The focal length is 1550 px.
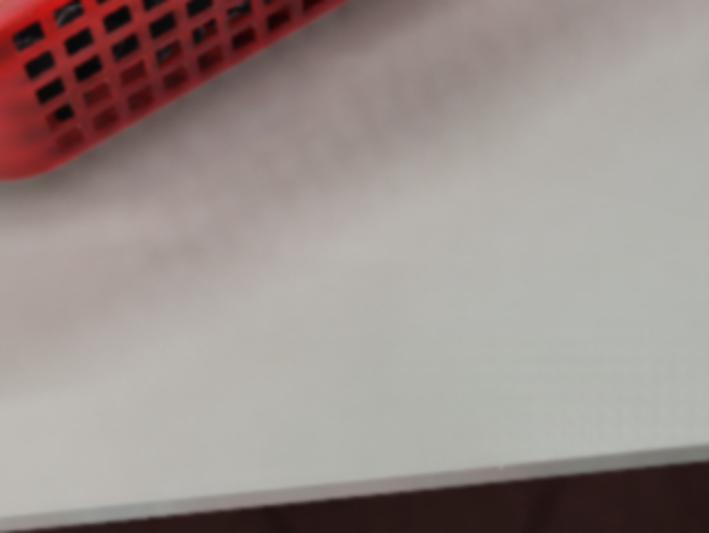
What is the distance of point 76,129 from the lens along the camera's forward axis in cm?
42.6

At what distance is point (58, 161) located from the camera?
0.415 m

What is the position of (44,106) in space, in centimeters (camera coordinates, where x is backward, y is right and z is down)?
(-38.8, -7.8, -4.0)

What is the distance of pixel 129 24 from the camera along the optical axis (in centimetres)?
38.0

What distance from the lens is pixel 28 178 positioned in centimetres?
41.8

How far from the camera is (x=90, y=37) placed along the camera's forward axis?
38.9 cm

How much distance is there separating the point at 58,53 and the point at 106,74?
2.2 centimetres

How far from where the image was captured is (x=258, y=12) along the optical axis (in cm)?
41.0

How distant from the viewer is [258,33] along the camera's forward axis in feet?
1.375

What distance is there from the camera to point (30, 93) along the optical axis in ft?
1.242

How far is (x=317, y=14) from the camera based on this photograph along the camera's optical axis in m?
0.430

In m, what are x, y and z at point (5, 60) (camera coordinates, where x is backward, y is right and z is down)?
(-0.361, -0.082, -0.048)

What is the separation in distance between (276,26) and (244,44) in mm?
10

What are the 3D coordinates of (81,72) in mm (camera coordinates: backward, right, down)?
(-398, -70, -50)
